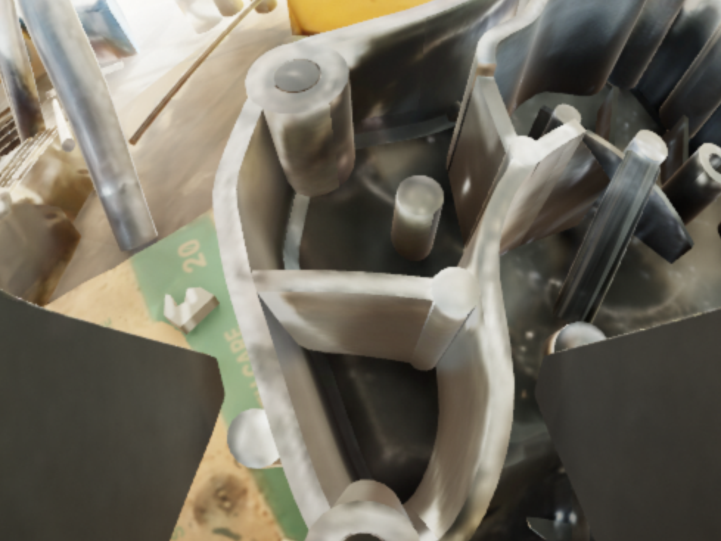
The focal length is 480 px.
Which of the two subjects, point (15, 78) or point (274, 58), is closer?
point (274, 58)

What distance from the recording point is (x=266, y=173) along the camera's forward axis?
4.66 inches

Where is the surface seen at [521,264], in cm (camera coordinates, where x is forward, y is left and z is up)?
(16.2, -5.7, 0.2)

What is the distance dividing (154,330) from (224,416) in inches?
3.05

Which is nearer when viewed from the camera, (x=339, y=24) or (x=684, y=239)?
(x=684, y=239)

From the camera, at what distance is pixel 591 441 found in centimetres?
7.5

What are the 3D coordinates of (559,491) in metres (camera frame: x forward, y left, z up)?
(0.142, -0.068, -0.076)

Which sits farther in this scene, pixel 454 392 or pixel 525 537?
pixel 525 537

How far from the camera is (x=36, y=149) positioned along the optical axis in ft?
1.510

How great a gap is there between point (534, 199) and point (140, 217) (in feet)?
1.212

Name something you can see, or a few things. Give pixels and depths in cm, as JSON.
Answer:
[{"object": "blue-grey metal tube", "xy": [62, 50], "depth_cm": 30.7}]

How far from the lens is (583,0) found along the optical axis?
0.472 ft

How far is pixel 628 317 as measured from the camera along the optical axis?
0.512 feet

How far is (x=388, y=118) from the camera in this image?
15.1 centimetres

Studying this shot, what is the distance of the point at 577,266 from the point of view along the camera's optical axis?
153mm

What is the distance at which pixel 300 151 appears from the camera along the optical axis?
12.0 centimetres

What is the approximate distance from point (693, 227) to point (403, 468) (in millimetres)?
163

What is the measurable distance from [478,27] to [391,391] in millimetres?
118
